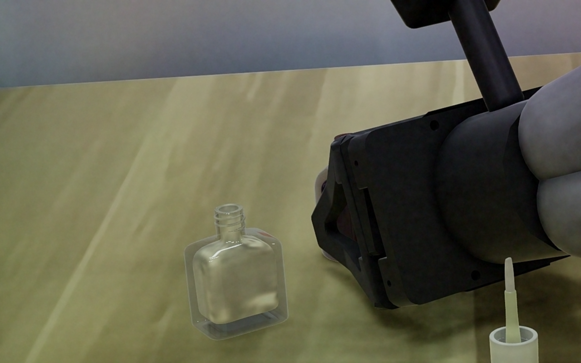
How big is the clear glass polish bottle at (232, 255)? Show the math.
True size ≈ 5.0 cm
Endpoints: (227, 204), (242, 334)
Apparent size = √((242 − 227)² + (334 − 204)²) = 131 px
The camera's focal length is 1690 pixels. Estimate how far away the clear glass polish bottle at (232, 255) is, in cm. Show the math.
Distance = focal length × true size / apparent size = 1690 × 5.0 / 131 = 64.5 cm
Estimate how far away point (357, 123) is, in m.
0.907
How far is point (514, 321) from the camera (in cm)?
55.3
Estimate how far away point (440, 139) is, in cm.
61.9
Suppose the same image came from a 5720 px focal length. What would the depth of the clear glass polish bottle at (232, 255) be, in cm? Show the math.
Distance = focal length × true size / apparent size = 5720 × 5.0 / 131 = 218.3 cm
